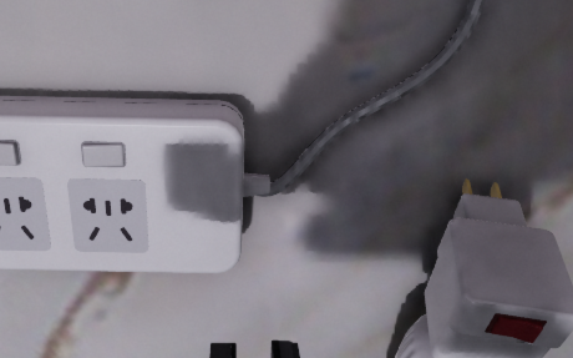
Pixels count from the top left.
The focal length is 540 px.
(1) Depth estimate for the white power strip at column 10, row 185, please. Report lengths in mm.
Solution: 210
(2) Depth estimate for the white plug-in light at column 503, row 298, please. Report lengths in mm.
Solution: 200
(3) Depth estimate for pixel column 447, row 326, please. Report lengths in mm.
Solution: 217
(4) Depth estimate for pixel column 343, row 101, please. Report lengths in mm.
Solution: 239
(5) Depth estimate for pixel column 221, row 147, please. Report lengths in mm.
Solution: 211
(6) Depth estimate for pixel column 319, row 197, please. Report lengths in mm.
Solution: 259
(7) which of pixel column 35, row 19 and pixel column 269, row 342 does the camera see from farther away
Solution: pixel column 269, row 342
